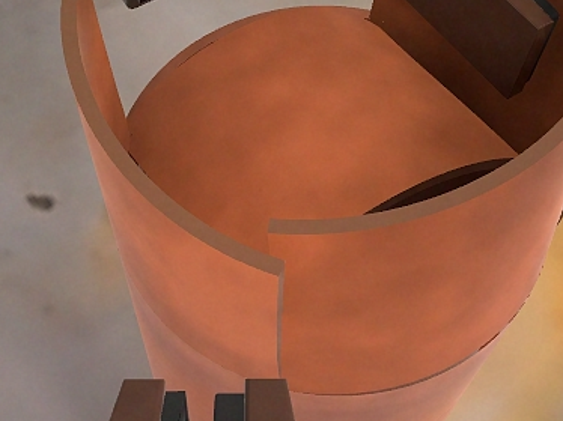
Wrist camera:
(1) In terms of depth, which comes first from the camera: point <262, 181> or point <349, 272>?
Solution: That's point <349, 272>.
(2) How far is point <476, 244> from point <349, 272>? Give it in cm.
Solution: roughly 2.4 centimeters
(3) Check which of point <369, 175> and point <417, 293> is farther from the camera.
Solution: Point <369, 175>, I'd say.
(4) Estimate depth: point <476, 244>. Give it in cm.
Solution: Its depth is about 17.8 centimeters.
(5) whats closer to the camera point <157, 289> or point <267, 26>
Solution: Should be point <157, 289>.
